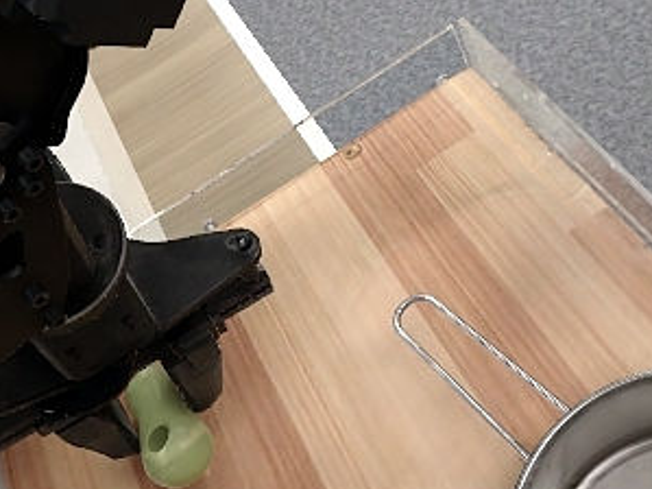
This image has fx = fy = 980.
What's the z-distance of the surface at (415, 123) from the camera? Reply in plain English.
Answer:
In this image, the depth of the surface at (415, 123) is roughly 418 millimeters.
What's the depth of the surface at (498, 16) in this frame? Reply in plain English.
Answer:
The camera is separated from the surface at (498, 16) by 1356 millimeters.
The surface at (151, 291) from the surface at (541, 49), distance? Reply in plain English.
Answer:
The 3D distance between the surface at (151, 291) and the surface at (541, 49) comes to 1092 millimeters.
